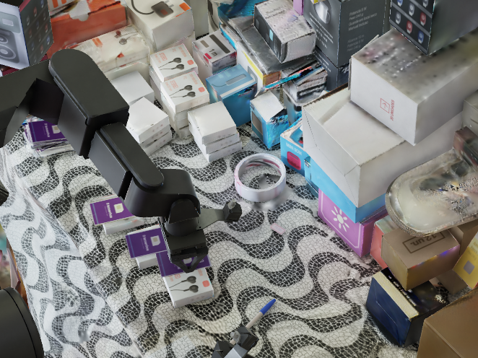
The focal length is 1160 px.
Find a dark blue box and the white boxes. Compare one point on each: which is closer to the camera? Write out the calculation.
Dark blue box: at (402, 325), depth ~ 195.3 cm
White boxes: at (202, 121), depth ~ 226.5 cm
Compare the depths: 195.3 < 226.5
Closer to the camera: dark blue box
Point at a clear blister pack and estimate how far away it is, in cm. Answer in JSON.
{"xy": [432, 210], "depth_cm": 190.8}
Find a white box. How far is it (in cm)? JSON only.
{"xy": [404, 90], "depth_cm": 184.1}
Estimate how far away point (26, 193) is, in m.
2.378
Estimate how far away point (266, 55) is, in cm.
226.6
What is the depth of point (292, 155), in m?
2.236
